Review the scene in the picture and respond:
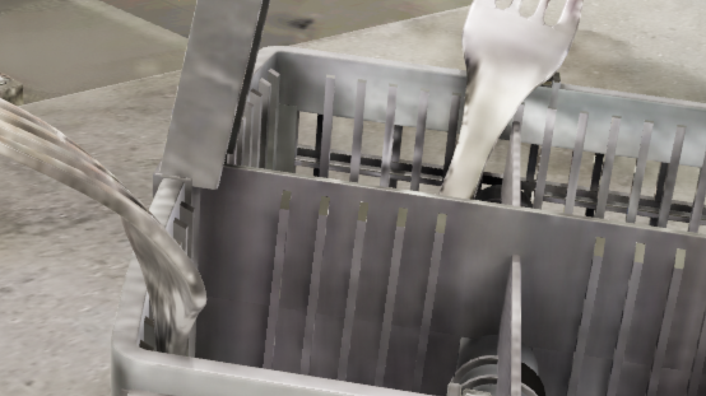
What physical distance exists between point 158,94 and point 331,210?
0.382 m

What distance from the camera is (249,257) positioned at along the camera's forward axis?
29.3 cm

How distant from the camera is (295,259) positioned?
29.2 centimetres

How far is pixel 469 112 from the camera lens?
346mm

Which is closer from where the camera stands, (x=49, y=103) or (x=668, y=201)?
(x=668, y=201)

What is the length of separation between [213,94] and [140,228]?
0.250ft

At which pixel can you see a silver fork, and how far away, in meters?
(180,293), 0.216 meters

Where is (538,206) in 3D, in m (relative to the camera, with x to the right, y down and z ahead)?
(0.042, 0.002, 0.359)

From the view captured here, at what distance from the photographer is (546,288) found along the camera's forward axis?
0.289 m

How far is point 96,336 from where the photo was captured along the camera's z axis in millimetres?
466

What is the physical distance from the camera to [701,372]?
0.290 m

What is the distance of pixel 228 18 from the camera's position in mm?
266

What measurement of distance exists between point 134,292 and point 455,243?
0.237 feet

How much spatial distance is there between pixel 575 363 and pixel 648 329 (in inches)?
0.57

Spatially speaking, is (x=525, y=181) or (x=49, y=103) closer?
(x=525, y=181)

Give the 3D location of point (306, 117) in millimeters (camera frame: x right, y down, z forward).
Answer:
(-19, -33, 654)

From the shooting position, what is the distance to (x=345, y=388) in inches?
8.61

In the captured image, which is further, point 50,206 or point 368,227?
point 50,206
